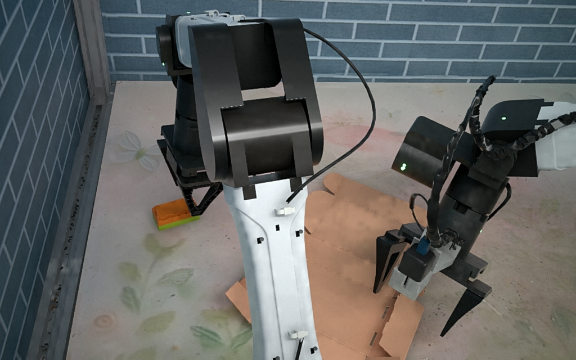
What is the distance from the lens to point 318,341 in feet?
2.282

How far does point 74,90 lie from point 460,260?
2.338ft

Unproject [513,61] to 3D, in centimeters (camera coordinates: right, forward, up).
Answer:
(47.3, 118.1, 25.0)

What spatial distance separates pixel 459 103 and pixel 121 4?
0.676 meters

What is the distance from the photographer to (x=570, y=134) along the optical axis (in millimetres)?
549

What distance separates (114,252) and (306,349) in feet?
1.330

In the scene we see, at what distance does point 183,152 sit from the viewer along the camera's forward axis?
738 millimetres

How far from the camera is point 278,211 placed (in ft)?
1.446

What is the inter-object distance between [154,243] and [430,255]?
400mm

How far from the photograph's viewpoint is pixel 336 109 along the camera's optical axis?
3.551 ft

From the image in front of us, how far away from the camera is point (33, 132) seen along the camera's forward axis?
73.9 cm

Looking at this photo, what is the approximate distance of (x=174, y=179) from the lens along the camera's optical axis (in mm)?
829

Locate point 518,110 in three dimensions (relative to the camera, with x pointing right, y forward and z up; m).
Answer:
(0.244, 0.595, 0.073)

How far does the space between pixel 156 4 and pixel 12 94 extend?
16.90 inches

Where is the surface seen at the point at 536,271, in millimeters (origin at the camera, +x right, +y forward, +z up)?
(364, 822, -134)

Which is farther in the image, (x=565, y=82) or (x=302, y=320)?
(x=565, y=82)

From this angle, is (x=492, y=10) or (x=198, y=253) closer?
(x=198, y=253)

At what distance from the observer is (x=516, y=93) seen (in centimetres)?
118.1

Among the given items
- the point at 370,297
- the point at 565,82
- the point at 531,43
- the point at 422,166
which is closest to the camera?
the point at 422,166

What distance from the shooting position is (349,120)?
106.0 centimetres

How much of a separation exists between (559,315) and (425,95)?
0.528 meters

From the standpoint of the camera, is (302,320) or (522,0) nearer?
(302,320)

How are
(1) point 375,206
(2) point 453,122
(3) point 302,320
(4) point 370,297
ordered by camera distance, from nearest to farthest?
(3) point 302,320, (4) point 370,297, (1) point 375,206, (2) point 453,122
